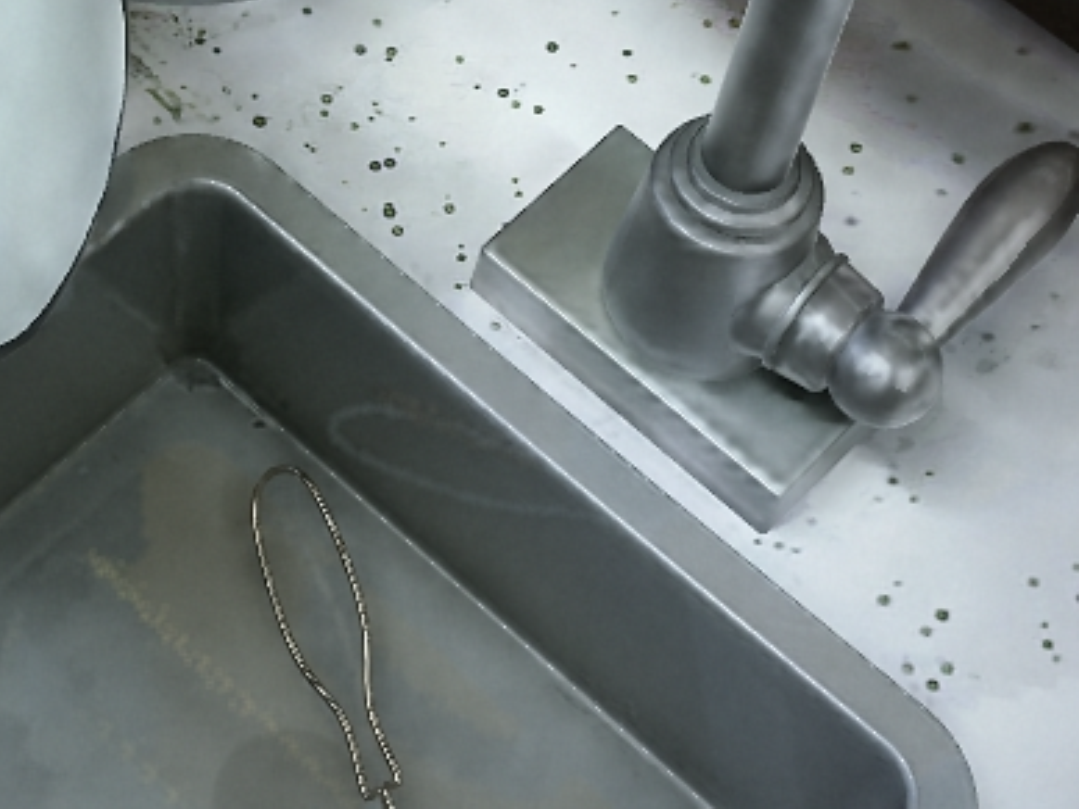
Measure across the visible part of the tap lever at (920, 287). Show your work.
Actual span ~ 7.2 cm
Edge pixels: (833, 400), (1030, 147)
Span in the image = sqrt((1030 - 833)**2 + (400 - 147)**2) = 321 px
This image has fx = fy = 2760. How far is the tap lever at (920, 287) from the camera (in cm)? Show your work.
Distance from the camera = focal length * actual span / span in the image = 2760 * 7.2 / 321 = 61.9 cm
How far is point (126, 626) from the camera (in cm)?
68.3
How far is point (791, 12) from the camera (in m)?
0.53
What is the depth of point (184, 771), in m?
0.66
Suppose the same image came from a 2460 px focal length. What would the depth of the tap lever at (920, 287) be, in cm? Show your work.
Distance from the camera = focal length * actual span / span in the image = 2460 * 7.2 / 321 = 55.2 cm
